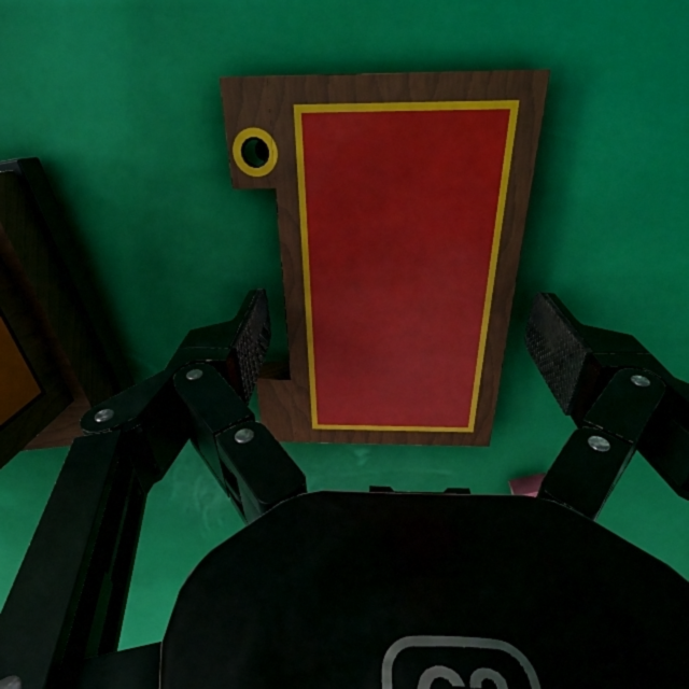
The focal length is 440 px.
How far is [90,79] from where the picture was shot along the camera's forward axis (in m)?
0.135

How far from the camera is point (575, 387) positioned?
119mm

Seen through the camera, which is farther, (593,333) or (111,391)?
(111,391)

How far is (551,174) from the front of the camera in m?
0.140

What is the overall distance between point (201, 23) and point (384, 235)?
0.080 metres

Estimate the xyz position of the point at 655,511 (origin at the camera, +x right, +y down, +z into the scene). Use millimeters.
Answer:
(139, 75, 199)

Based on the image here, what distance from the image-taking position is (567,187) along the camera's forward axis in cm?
14.2

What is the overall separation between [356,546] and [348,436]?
0.347 feet

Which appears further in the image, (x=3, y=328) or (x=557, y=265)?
(x=557, y=265)

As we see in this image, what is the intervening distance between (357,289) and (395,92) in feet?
0.186

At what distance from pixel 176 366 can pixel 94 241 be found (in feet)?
0.254

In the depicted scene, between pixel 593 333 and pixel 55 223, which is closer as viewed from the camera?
pixel 593 333

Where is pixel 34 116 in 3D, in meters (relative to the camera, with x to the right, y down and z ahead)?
(-0.098, -0.072, 0.141)

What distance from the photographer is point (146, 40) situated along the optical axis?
0.130 m

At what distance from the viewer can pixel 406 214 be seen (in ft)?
0.439

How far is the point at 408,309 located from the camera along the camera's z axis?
14.7 centimetres

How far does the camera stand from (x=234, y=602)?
0.203 feet

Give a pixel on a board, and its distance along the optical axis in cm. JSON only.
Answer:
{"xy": [410, 163], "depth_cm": 12.8}
